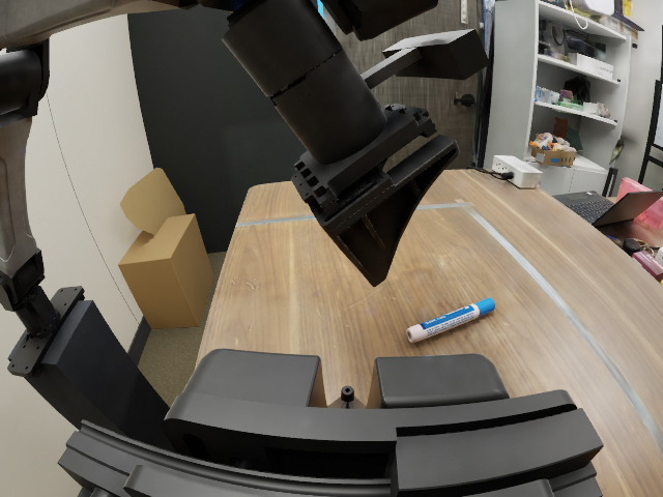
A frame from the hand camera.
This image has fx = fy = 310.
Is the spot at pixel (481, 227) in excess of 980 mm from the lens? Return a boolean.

False

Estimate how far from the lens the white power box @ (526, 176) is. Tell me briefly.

642 mm or so.

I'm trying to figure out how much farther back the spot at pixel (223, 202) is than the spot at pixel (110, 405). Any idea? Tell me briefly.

1565 mm farther.

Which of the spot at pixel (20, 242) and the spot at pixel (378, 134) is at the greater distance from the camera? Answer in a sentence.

That's the spot at pixel (20, 242).

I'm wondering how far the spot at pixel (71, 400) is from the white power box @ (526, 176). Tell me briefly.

roughly 1036 mm

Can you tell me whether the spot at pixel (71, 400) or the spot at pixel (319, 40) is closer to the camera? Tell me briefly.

The spot at pixel (319, 40).

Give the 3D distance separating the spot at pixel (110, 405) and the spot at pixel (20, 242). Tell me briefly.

~304 mm

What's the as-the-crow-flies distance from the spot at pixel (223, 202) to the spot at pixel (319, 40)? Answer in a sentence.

It's about 1948 mm.

